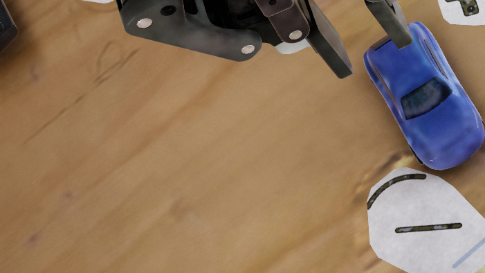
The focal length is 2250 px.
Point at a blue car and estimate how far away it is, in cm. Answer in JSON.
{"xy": [441, 102], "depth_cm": 96.0}
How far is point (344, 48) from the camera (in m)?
0.89
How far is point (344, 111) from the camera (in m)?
0.98
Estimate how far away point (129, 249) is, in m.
0.99
